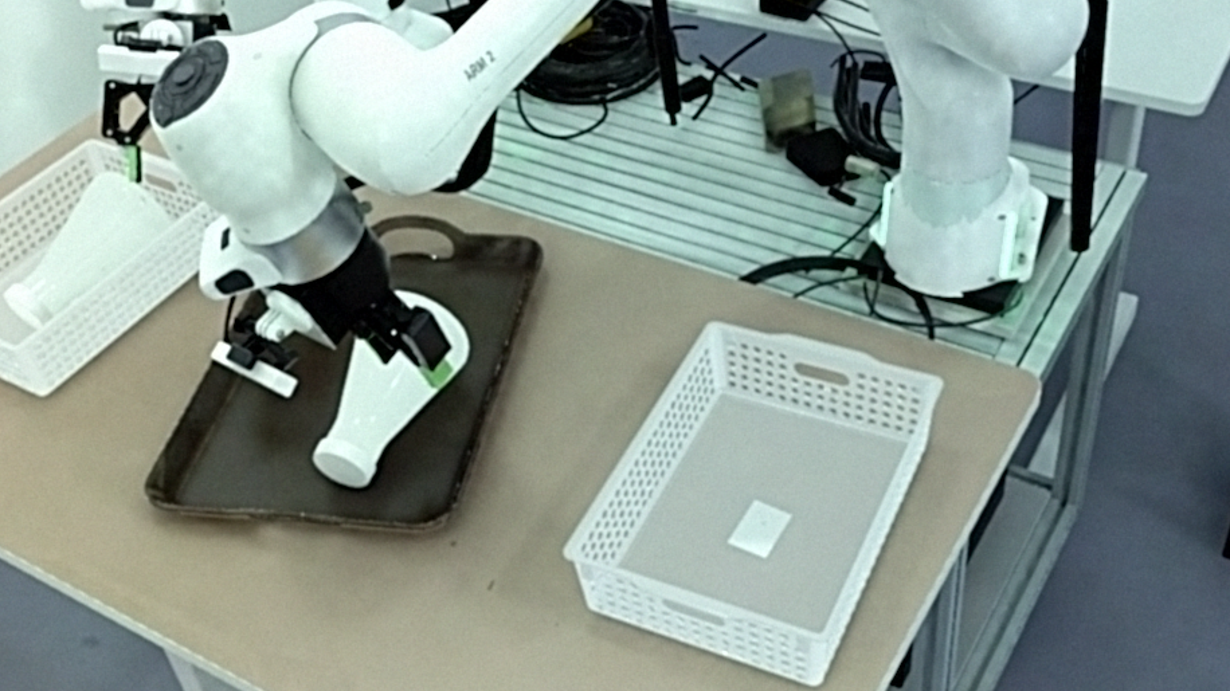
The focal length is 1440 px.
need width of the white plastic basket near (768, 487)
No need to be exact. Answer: about 0.2 m
